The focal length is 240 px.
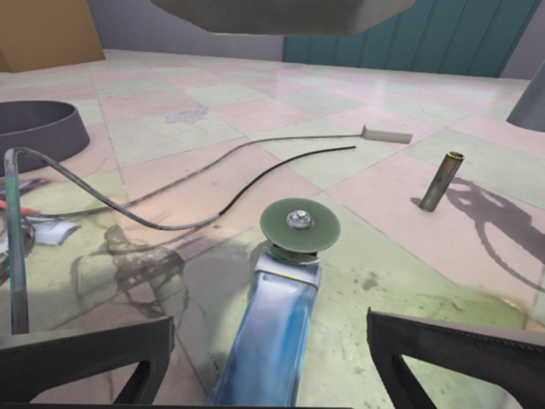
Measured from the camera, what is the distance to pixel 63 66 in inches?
52.89

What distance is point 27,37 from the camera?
116.2 centimetres

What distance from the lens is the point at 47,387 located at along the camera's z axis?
0.134 feet

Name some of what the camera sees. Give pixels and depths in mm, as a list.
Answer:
- blue angle grinder (306,225): 232 mm
- power cord (21,320): 113 mm

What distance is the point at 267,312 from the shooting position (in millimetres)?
190

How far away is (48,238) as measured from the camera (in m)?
0.305

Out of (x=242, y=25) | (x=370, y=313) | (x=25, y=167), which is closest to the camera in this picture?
(x=242, y=25)

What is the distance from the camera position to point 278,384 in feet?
0.501

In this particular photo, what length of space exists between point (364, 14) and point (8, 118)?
2.764 feet

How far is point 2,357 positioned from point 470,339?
7.9cm

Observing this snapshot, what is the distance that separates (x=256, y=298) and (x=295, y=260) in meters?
0.051

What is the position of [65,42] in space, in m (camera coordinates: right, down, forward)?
(-1.162, -0.913, 1.338)

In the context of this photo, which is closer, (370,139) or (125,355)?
(125,355)

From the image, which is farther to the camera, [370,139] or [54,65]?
[54,65]

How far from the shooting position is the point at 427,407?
67mm

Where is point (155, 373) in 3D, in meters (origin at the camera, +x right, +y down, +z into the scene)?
(-0.038, 0.054, 0.076)

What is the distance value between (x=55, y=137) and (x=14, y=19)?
1.250 m

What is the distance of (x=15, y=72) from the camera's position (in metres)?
1.135
